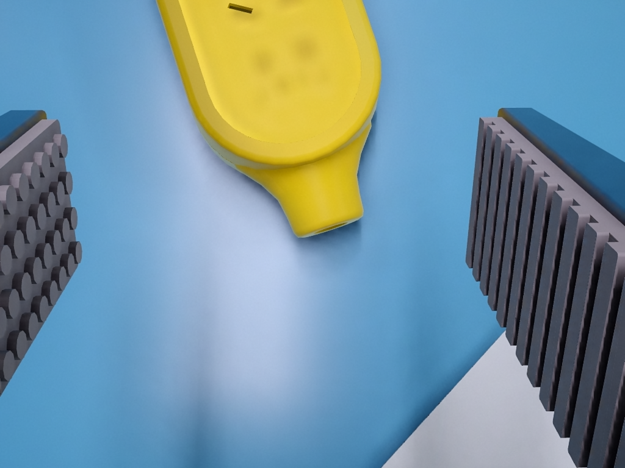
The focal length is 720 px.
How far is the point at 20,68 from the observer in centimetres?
23.4

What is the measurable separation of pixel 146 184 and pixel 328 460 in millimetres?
106

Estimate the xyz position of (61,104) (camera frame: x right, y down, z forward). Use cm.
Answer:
(-8.1, -4.2, 23.3)

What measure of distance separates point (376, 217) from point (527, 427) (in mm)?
80

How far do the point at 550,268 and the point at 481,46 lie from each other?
18.3 centimetres

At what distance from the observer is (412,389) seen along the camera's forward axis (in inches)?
9.03

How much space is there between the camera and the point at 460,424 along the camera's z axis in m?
0.22

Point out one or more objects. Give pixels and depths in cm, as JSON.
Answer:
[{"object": "yellow power strip", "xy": [279, 81], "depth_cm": 20.5}]

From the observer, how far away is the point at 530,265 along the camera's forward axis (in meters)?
0.08

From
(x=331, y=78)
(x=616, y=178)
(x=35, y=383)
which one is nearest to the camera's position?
(x=616, y=178)

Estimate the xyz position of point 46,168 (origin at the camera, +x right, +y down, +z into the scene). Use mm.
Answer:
(-32, -8, 87)

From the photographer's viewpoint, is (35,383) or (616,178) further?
(35,383)

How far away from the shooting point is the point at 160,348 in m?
0.23

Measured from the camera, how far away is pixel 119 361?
0.23 metres

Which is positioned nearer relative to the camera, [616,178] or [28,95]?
[616,178]

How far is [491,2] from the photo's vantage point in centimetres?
24.0

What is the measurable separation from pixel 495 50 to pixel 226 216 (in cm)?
10.5

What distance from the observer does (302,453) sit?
227 millimetres
